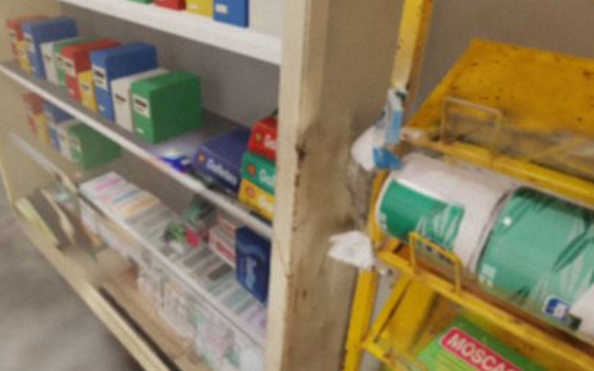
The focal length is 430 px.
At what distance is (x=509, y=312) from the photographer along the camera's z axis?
0.462 m

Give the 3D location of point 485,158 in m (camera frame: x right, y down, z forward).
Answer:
(0.161, -0.026, 0.392)

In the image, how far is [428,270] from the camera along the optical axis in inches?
19.81

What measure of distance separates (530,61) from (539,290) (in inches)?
9.67

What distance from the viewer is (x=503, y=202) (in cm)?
40.9

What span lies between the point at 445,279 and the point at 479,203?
0.387ft

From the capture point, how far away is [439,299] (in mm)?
602

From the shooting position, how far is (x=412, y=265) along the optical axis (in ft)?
1.578

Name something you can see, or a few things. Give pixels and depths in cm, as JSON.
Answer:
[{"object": "crumpled white bag", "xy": [355, 249], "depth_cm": 51.0}, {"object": "toilet roll", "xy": [550, 267], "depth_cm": 37.2}]

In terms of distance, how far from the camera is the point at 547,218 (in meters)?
0.384

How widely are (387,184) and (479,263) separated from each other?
0.106m

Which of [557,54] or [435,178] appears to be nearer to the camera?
[435,178]

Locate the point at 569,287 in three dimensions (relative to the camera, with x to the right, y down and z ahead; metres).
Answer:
(0.208, 0.075, 0.367)

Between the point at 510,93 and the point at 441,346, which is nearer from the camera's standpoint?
the point at 510,93

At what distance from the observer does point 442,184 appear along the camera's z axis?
42.9 centimetres

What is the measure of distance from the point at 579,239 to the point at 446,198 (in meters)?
0.101

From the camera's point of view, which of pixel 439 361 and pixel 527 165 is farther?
pixel 439 361

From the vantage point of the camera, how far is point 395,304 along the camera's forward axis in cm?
61.4
